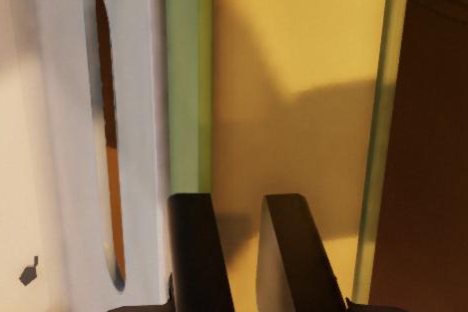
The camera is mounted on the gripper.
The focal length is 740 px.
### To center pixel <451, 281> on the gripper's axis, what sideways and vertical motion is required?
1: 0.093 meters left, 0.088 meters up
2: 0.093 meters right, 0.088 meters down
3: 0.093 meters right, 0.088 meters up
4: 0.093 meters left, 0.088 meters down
2

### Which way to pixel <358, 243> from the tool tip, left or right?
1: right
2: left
1

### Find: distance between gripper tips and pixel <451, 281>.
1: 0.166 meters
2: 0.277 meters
1

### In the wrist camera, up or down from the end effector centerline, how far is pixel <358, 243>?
0.014 meters down

